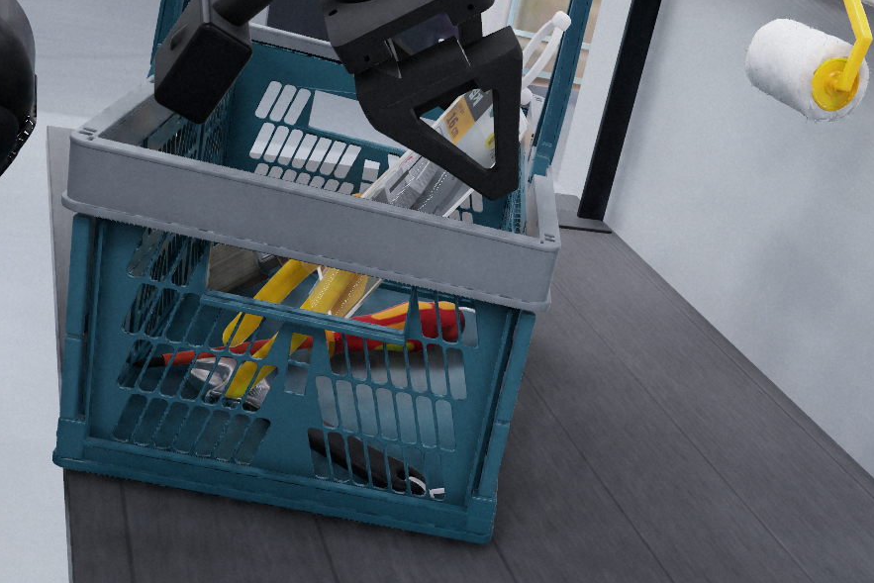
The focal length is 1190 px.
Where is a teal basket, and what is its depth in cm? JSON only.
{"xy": [109, 414], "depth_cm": 52.2}
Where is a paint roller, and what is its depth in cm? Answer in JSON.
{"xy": [826, 87], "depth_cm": 60.7}
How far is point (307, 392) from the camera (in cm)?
52.4
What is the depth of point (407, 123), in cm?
47.9
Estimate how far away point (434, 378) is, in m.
0.696
